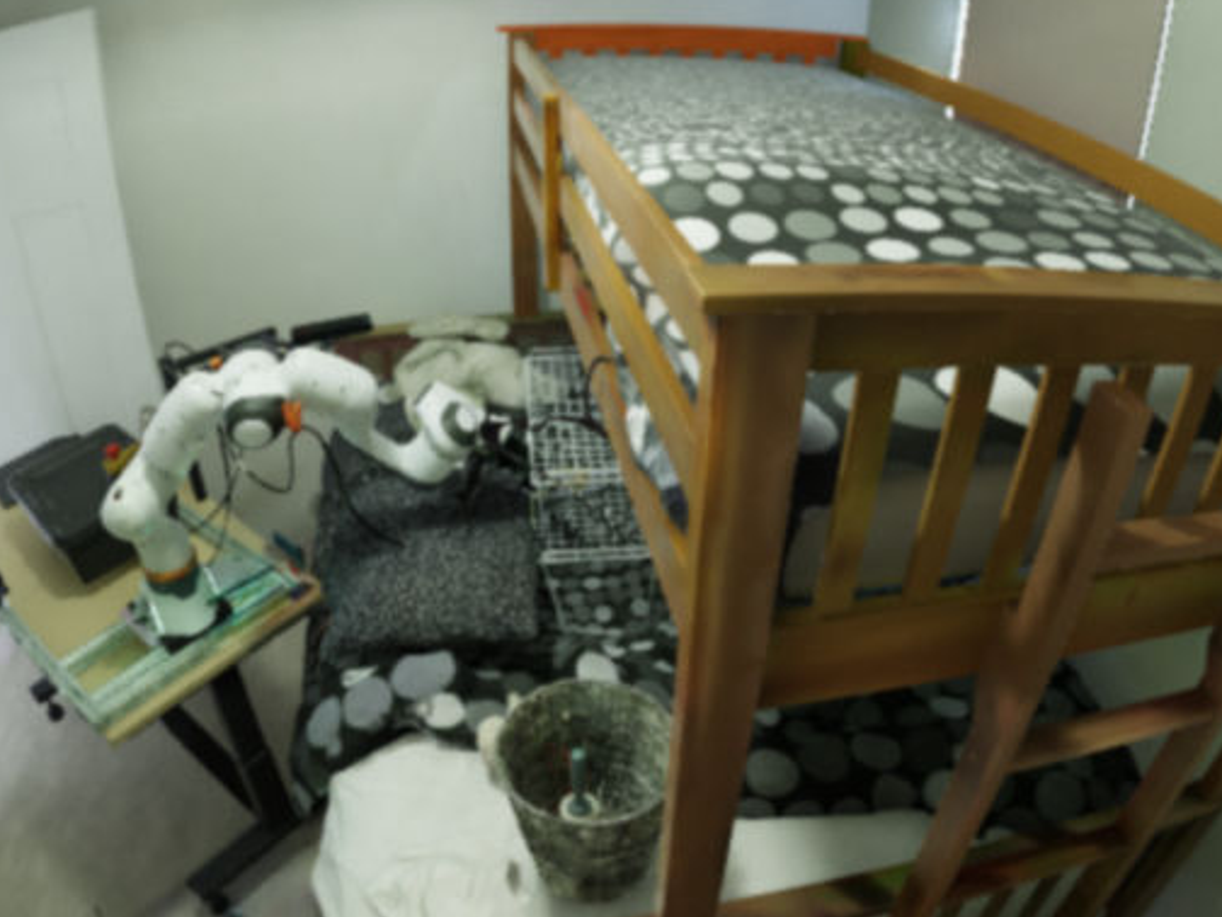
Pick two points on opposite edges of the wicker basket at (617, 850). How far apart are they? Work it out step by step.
Real span ≈ 35.5 cm
Edges: (567, 899), (587, 677)
Apparent span = √((587 - 567)² + (899 - 677)²) = 223 px
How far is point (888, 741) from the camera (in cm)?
160.2
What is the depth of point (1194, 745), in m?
1.072
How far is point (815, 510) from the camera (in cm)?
83.7
